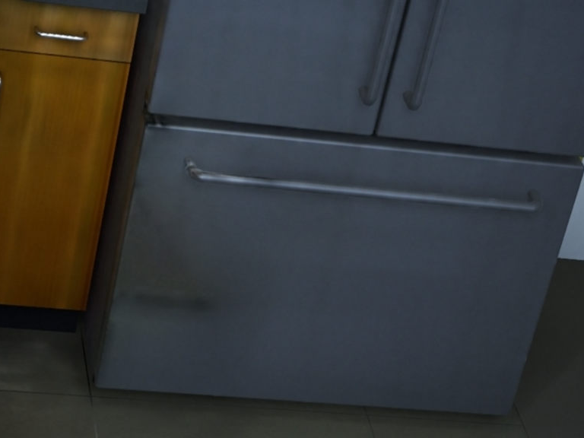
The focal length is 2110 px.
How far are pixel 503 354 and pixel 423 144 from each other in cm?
54.8

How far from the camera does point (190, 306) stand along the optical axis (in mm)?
4272

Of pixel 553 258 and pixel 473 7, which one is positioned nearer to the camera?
pixel 473 7

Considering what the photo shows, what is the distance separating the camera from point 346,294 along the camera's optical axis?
432.0cm

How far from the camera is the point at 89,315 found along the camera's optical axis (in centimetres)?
453.8

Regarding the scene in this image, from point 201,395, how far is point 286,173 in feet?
1.968

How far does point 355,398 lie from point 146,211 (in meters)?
0.664

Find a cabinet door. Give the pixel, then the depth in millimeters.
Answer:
(30, 261), 4384 millimeters

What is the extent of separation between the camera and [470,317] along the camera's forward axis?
440.3cm

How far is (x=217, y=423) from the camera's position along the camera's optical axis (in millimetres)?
4402

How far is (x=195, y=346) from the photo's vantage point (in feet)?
14.191

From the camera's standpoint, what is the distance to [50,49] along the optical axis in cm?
414.2

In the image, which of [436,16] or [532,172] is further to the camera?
[532,172]

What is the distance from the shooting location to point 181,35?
3948 mm

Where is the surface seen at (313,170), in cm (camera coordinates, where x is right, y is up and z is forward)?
(4.3, 9.5, 415.2)

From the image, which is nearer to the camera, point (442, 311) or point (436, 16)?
point (436, 16)

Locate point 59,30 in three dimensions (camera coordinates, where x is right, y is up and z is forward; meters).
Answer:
(-0.454, 0.368, 4.124)

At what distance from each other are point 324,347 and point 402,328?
16.7cm
